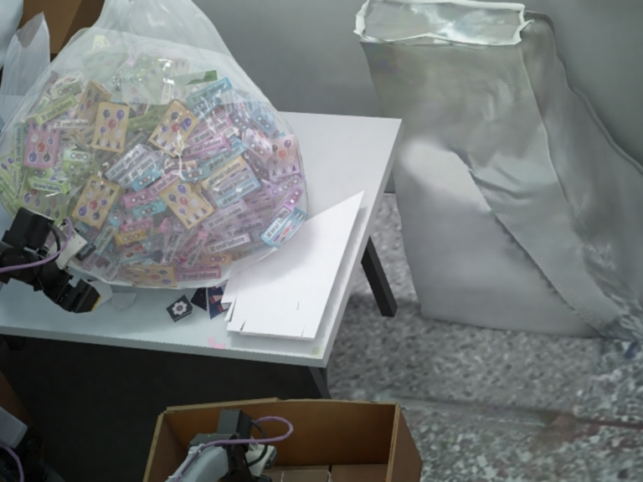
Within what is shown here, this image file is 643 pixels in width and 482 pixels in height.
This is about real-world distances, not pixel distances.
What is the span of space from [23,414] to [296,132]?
82.7 cm

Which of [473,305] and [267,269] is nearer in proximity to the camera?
[267,269]

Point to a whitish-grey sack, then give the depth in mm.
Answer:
[491, 114], 4694 mm

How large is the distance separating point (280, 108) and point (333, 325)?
39.91 inches

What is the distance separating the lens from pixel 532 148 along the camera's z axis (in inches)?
185.81

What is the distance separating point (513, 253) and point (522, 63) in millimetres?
528

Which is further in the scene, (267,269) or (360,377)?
(360,377)

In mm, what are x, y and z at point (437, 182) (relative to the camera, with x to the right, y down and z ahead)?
(246, -125, 4854)

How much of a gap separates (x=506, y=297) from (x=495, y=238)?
18.0 centimetres

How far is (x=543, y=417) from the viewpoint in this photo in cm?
497.3

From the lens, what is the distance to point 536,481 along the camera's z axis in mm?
4879

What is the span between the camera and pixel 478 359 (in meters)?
5.109

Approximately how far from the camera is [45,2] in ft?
16.562

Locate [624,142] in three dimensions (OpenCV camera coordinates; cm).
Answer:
(67.0, -21.8, 506.3)

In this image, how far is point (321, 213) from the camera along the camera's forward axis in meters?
4.554

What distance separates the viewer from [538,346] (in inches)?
200.40

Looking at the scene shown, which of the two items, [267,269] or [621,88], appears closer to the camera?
[267,269]

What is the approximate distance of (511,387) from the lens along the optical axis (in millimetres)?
5040
